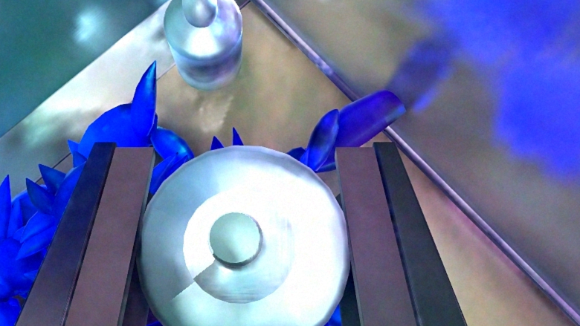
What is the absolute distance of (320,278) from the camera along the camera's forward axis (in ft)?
0.29

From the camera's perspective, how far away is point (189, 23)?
0.787 feet

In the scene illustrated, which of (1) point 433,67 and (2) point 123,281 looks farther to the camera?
(1) point 433,67

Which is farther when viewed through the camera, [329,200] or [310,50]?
[310,50]

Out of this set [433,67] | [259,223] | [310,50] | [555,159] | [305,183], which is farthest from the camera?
[310,50]

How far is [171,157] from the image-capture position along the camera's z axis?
24.0 centimetres

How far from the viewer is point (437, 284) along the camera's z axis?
3.34 inches

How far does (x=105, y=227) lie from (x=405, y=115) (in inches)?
7.85

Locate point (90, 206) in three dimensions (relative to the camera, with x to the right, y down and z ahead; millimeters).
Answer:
(-35, 8, 93)

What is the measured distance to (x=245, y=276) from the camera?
0.07 meters

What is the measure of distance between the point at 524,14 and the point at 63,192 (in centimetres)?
18.8

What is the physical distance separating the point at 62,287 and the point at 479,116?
0.563 ft

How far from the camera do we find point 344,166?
104 millimetres

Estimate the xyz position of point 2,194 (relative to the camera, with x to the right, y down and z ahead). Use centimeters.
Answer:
(-13.3, 1.5, 24.5)

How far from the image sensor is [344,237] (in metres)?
0.09

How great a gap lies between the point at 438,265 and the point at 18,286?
214 millimetres

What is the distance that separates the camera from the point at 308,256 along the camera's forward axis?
85mm
